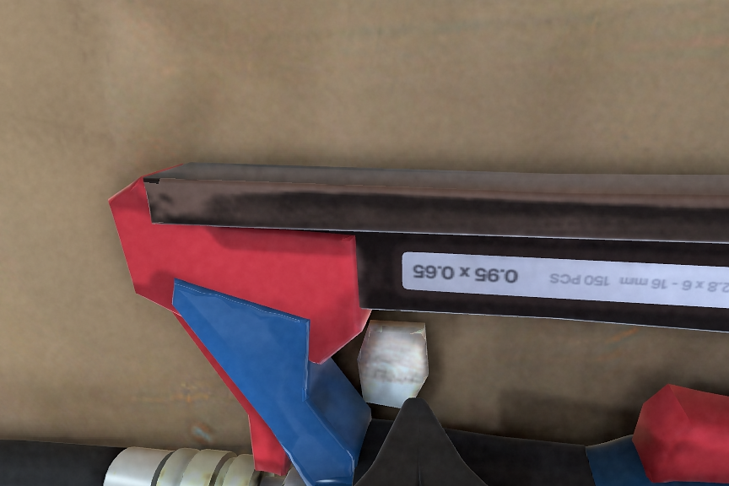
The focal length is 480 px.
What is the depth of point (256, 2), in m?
0.102
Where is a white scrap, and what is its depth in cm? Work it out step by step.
Location: (390, 384)
Endpoints: (357, 362), (428, 366)
Apparent size = √((428 - 357)² + (366 - 362)²) = 71 px
Actual size ≈ 1.9 cm
Distance = focal length × actual size / apparent size = 480 × 1.9 / 71 = 12.8 cm
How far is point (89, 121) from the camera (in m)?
0.115
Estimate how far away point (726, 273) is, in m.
0.091
